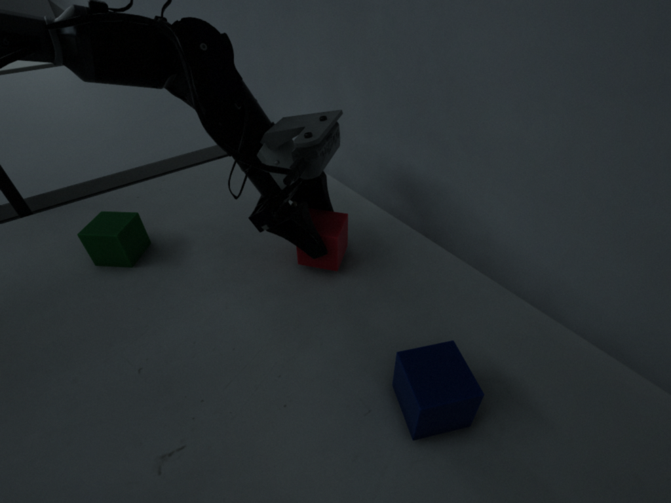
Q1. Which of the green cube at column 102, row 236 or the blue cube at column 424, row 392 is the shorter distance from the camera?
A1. the blue cube

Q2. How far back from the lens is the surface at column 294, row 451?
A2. 290 millimetres

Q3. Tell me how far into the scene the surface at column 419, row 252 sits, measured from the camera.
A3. 473 millimetres

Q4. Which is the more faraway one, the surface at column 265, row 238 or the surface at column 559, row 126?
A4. the surface at column 265, row 238

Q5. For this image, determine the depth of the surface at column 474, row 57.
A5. 342 millimetres

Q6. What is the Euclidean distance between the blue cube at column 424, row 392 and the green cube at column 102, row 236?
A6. 395 millimetres

